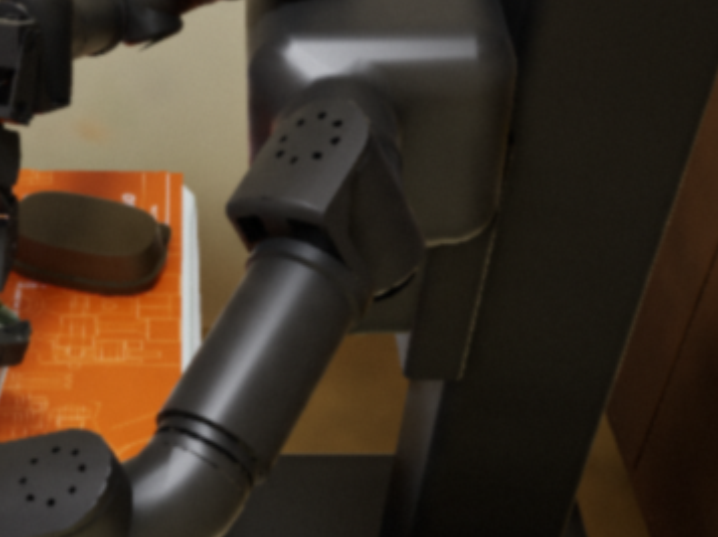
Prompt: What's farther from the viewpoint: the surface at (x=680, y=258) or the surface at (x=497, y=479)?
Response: The surface at (x=680, y=258).

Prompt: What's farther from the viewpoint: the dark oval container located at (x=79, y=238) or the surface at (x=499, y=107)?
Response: The dark oval container located at (x=79, y=238).

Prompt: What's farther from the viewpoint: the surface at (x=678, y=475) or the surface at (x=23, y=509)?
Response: The surface at (x=678, y=475).

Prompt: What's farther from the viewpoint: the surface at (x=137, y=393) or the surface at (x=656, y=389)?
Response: The surface at (x=656, y=389).

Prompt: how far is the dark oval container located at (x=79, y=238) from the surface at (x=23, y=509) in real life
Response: 2.5 ft.

